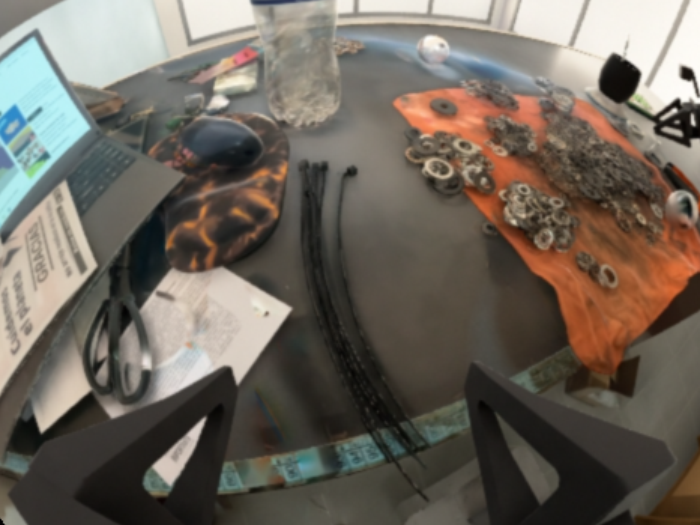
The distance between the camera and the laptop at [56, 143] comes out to 233 mm.
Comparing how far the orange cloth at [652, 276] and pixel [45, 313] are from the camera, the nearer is pixel [45, 313].
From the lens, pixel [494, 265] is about 224 mm away.
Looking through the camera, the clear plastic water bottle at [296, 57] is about 233 mm away.
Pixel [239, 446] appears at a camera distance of 159 mm.
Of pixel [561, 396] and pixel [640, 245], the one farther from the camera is pixel [561, 396].
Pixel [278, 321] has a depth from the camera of 199 mm.
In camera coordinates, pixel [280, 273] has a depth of 220 mm.
